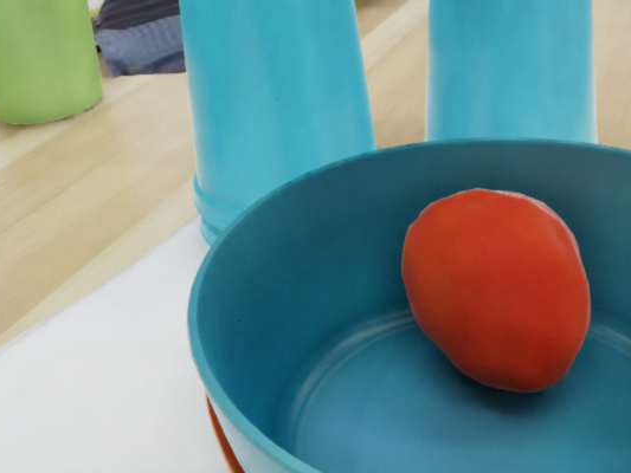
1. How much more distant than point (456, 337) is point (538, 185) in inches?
1.3 inches.
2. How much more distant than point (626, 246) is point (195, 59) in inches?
2.6 inches.
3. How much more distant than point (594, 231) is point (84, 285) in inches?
3.7 inches.
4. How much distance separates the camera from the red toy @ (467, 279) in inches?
6.4 inches.
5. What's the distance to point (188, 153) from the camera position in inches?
15.2 inches.
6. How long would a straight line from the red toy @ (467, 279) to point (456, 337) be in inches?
0.6 inches.
